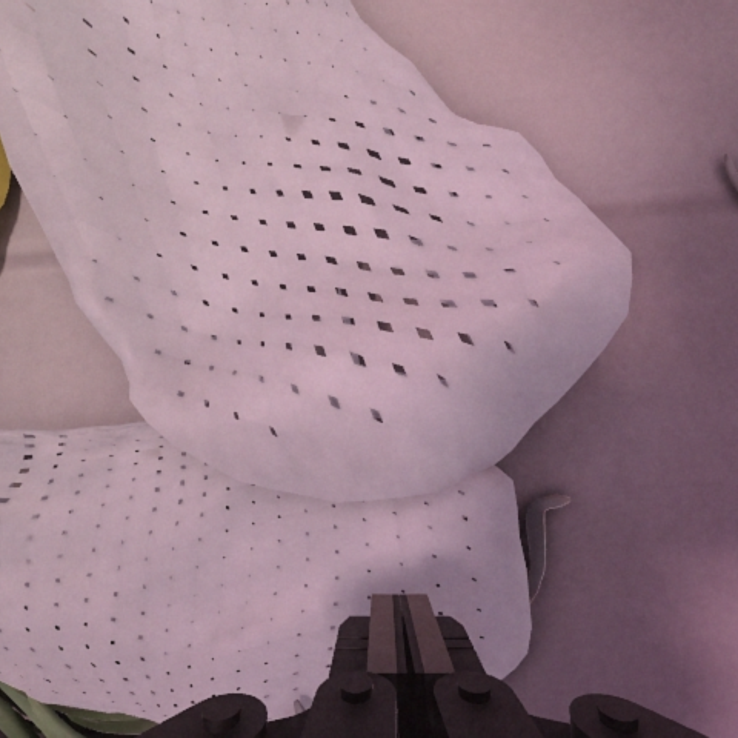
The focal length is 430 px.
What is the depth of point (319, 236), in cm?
18.5
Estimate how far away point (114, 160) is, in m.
0.180
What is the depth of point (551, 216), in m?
0.178
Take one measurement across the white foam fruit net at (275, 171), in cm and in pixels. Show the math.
Actual size ≈ 17.7 cm
Opposite edges: (110, 345), (393, 48)
Size in pixels = √((393 - 110)² + (345 - 48)²) = 410 px
